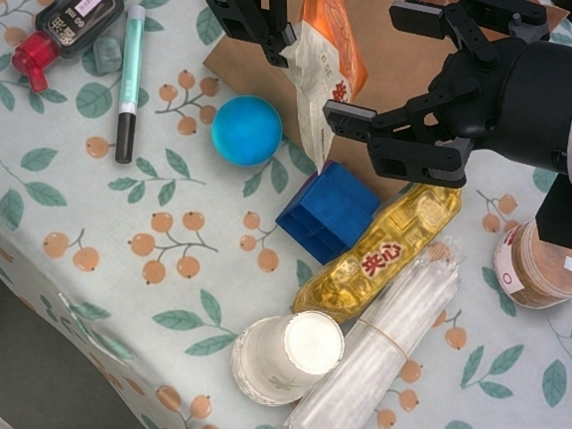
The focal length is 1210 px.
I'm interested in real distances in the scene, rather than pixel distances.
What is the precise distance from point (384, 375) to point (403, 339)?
0.04 metres

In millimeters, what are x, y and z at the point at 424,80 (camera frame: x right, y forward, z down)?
(108, 950, -104)

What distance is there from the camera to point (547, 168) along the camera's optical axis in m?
0.72

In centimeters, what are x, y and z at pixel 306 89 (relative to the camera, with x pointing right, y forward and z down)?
(1.3, 77.6, -8.0)

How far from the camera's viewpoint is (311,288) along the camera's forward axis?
104.4 cm

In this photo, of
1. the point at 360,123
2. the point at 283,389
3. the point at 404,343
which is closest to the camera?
the point at 360,123

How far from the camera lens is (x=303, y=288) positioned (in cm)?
107.2

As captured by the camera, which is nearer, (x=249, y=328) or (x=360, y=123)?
(x=360, y=123)

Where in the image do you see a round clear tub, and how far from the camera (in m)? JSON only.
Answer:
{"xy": [532, 297], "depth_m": 1.139}

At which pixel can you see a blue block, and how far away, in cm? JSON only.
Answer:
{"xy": [327, 202], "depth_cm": 105.7}

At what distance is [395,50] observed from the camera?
944 mm

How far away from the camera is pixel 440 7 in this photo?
80.2 centimetres

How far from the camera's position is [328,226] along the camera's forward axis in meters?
1.05

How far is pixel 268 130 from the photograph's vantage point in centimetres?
106.0

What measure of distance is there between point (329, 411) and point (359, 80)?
31.6cm

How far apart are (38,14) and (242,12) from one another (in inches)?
15.65

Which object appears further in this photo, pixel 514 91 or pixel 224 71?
pixel 224 71

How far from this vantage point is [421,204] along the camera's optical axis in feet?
3.61

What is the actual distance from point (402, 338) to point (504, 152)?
1.234 ft

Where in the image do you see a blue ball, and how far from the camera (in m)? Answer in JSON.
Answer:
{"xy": [255, 122], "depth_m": 1.055}
